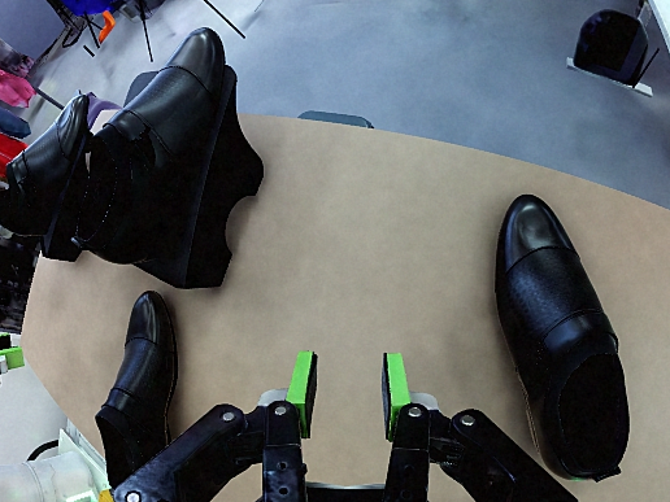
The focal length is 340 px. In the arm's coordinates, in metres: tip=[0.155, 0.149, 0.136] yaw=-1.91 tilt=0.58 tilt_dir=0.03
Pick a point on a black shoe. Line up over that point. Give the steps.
Black shoe: pixel (155, 369)
Going straight down, the gripper lands at: (391, 350)
Error right in the picture ~ -0.262 m
Error up in the picture ~ -0.043 m
Picture right, in the arm's axes = (cos(yaw), sin(yaw)) = (cos(-1.91), sin(-1.91)) = (-0.333, -0.943)
Picture up, in the arm's axes = (-sin(yaw), cos(yaw)) = (0.943, -0.333)
Move = error right * picture right + error up * picture up = -0.262 * (-0.333, -0.943) + (-0.043) * (0.943, -0.333) = (0.047, 0.261) m
Goal = tip + move = (0.155, 0.149) + (0.047, 0.261) = (0.202, 0.410) m
Distance to move = sqrt(0.047**2 + 0.261**2) = 0.265 m
Lined up before moving (within 0.02 m)? 0.265 >= 0.02, so no
